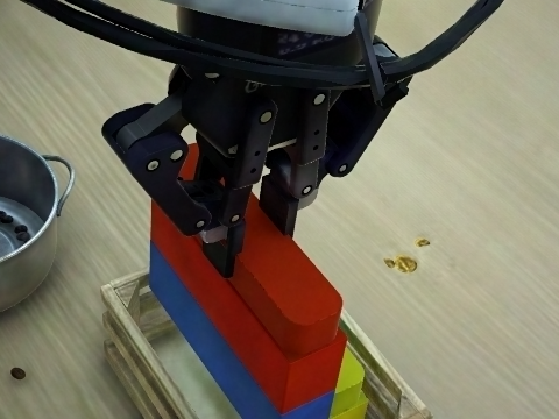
What's the depth of pixel <467, 15> in this frame, in centimeters? Number only.
34.4
Which is the more distant of the long blue toy block @ <160, 268> and pixel <308, 391>?
long blue toy block @ <160, 268>
Please report the distance between the lens and pixel <131, 98>. (Unit: centimeters) Number only.
78.6
Give the depth of pixel <264, 310> relative to the camera. (Unit: centimeters) Number only.
45.4
How far back from the lens is pixel <297, 293>, in centimeters? Number only.
44.9
